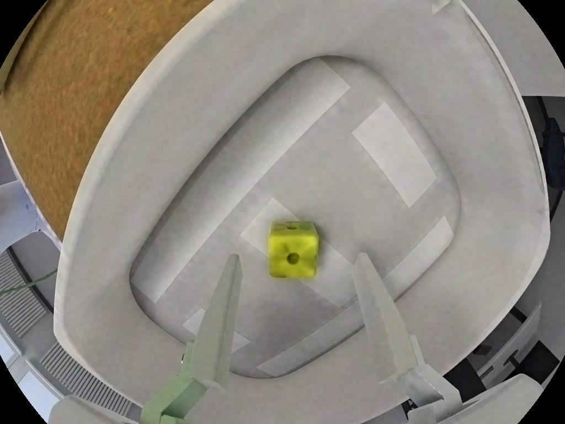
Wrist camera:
Euclidean distance the yellow block at (x=289, y=251) to pixel (x=212, y=138) (centimeters):
10
the yellow block at (x=289, y=251) depth (centimeters):
15
pixel (x=324, y=328) camera range (centimeters):
21
pixel (x=480, y=155) vs pixel (x=213, y=395) nearer camera:
pixel (x=480, y=155)
straight-line distance pixel (x=363, y=402) to pixel (x=480, y=155) (centimeters):
25
pixel (x=320, y=303) vs pixel (x=212, y=138) farther:
pixel (x=320, y=303)
pixel (x=153, y=13) depth (from camera) (centimeters):
12
